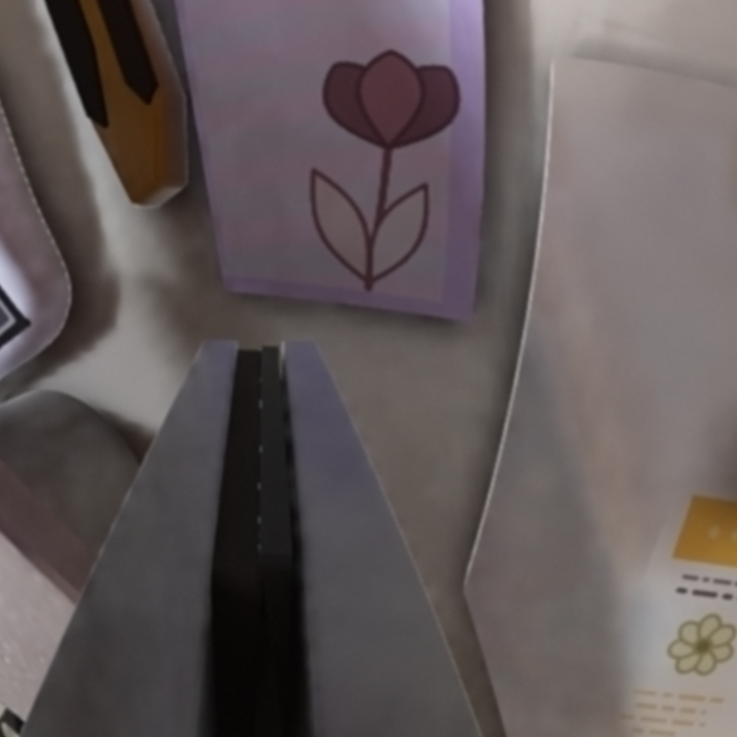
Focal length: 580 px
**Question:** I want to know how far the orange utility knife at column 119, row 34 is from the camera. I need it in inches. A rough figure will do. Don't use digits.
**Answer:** five inches

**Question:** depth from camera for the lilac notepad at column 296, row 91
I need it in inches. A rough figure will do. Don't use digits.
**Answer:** five inches

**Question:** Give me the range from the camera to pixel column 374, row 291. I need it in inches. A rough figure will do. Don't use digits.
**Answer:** five inches

